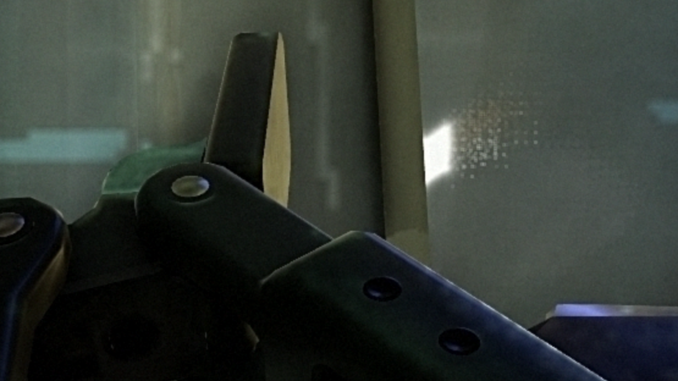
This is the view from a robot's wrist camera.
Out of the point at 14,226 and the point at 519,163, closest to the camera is the point at 14,226.
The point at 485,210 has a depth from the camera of 16.3 centimetres.
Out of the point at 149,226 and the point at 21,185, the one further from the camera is the point at 21,185.
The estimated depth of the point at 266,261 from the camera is 10.1 centimetres.
